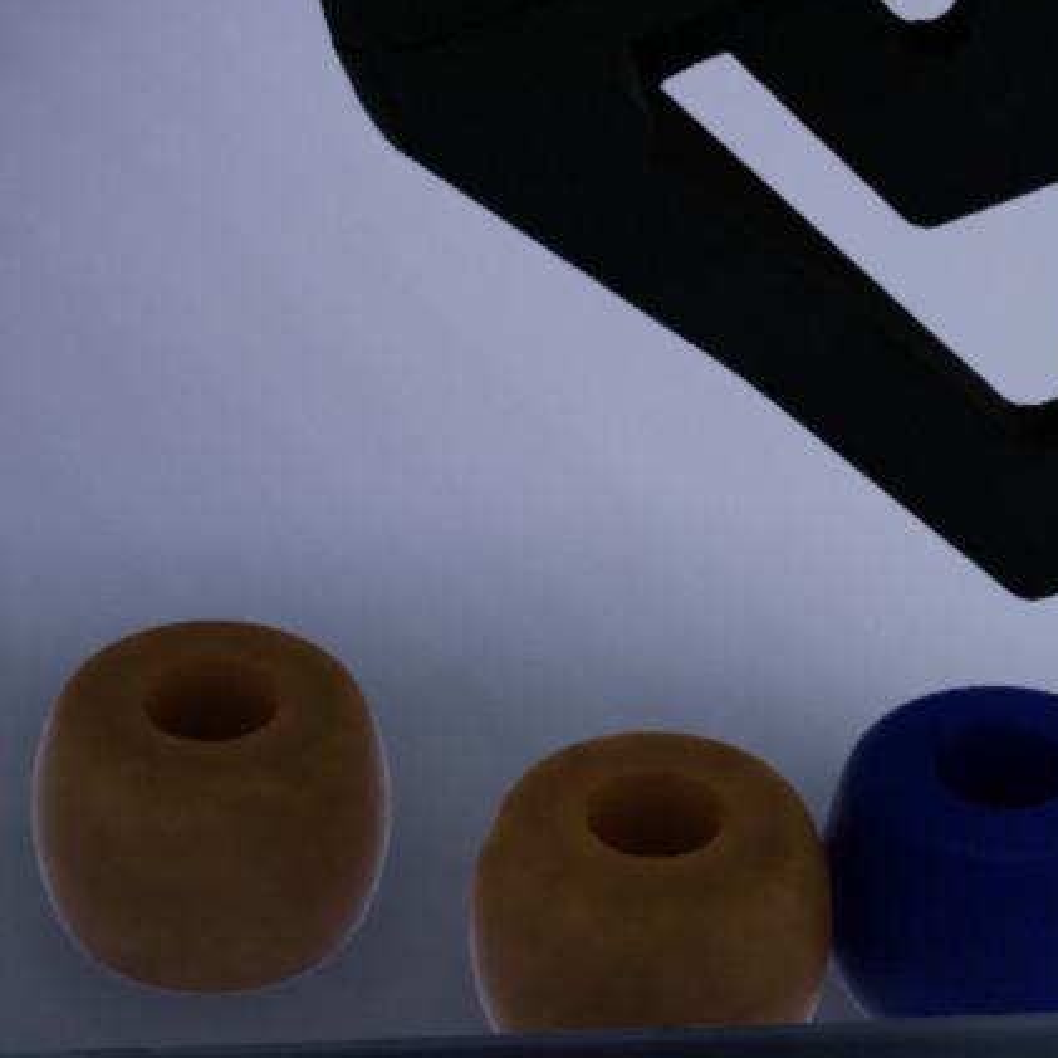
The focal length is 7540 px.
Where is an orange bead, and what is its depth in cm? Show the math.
Location: (197, 845)
Endpoints: (211, 620), (211, 995)
Apparent size = 995 − 620 = 375 px
Actual size ≈ 3.0 cm
Distance from the camera = focal length × actual size ÷ apparent size = 7540 × 3.0 ÷ 375 = 60.3 cm
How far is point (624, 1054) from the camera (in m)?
0.534
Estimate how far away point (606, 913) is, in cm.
57.8
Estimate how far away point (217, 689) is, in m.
0.603
